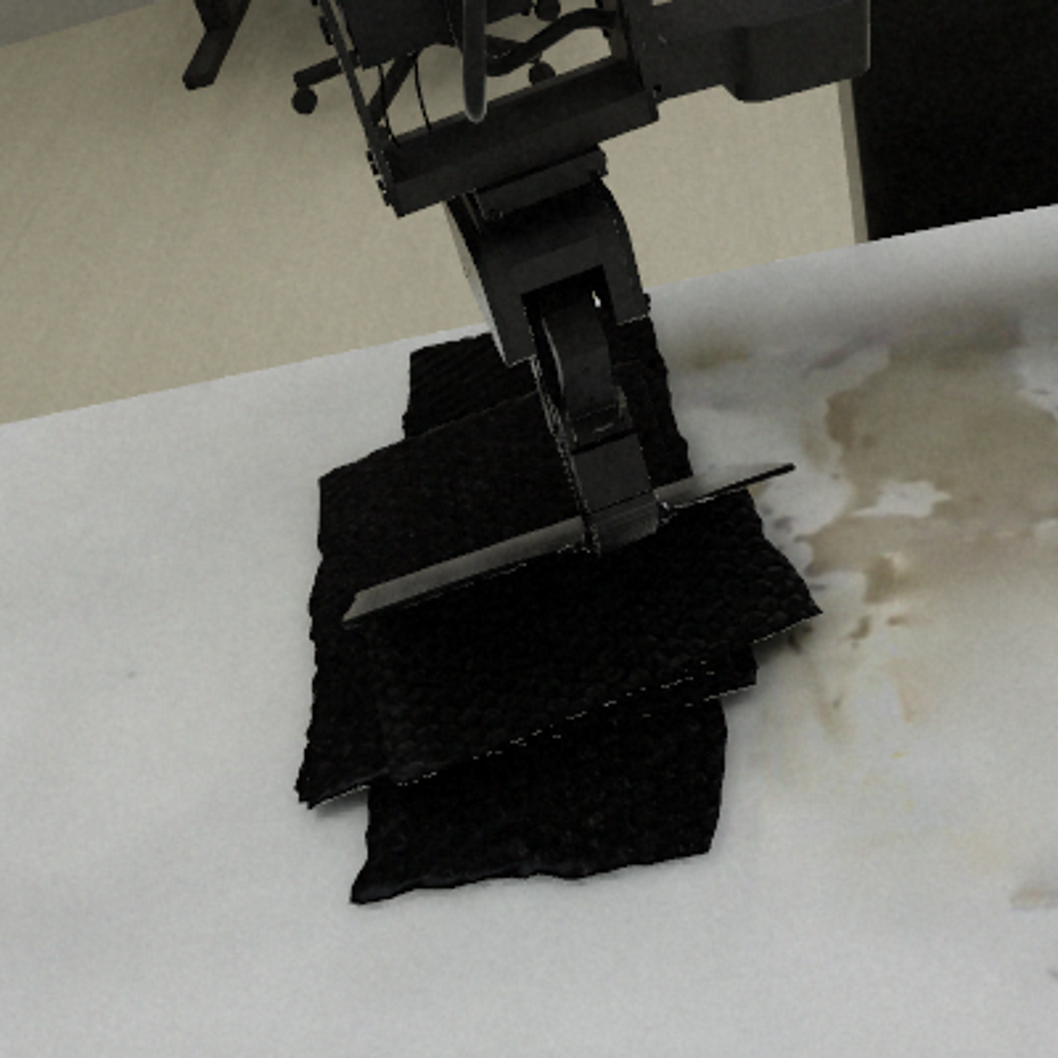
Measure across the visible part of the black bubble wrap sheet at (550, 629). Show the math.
True size ≈ 20.6 cm
Edge pixels: (376, 691), (775, 550)
Apparent size = √((775 - 376)² + (691 - 550)²) = 423 px
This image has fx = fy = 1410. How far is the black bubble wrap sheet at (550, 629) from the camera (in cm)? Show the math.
Distance = focal length × true size / apparent size = 1410 × 20.6 / 423 = 68.7 cm
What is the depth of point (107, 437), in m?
0.970
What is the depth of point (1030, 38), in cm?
94.7
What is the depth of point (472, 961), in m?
0.577
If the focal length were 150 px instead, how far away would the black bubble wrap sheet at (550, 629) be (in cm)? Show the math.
Distance = focal length × true size / apparent size = 150 × 20.6 / 423 = 7.3 cm
